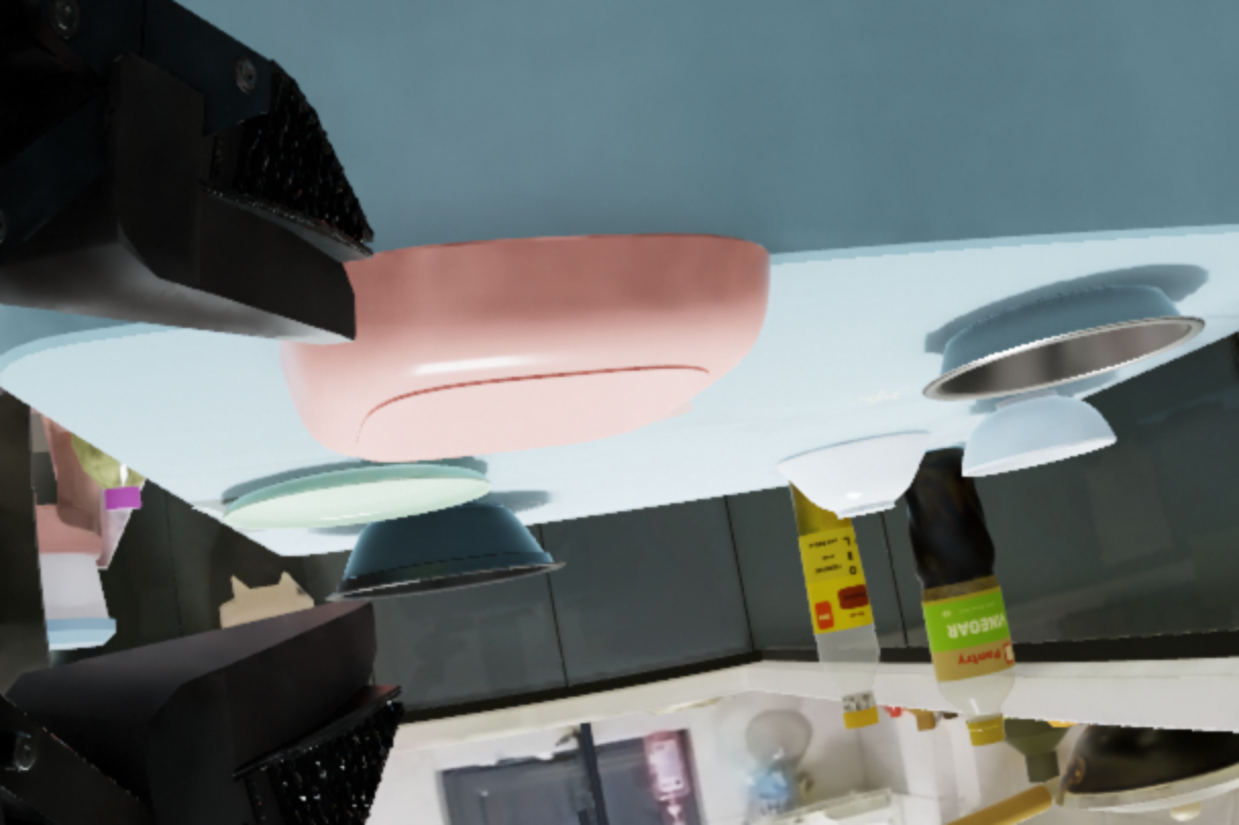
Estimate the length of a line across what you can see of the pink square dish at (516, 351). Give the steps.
Real size ≈ 12.1 cm
Edges: (281, 367), (763, 318)
Size in pixels = √((763 - 281)² + (367 - 318)²) = 484 px
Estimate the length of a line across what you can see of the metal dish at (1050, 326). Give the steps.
Real size ≈ 9.7 cm
Edges: (941, 369), (1177, 310)
Size in pixels = √((1177 - 941)² + (369 - 310)²) = 243 px
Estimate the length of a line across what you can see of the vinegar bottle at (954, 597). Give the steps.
Real size ≈ 6.4 cm
Edges: (921, 604), (1000, 589)
Size in pixels = √((1000 - 921)² + (604 - 589)²) = 80 px
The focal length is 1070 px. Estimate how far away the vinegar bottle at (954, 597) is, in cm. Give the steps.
Depth = focal length · real size / size in pixels = 1070 · 6.4 / 80 = 85.6 cm
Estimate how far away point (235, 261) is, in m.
0.138
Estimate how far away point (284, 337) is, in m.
0.177
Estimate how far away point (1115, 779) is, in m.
1.132
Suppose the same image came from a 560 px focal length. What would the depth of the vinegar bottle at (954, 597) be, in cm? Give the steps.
Depth = focal length · real size / size in pixels = 560 · 6.4 / 80 = 44.8 cm
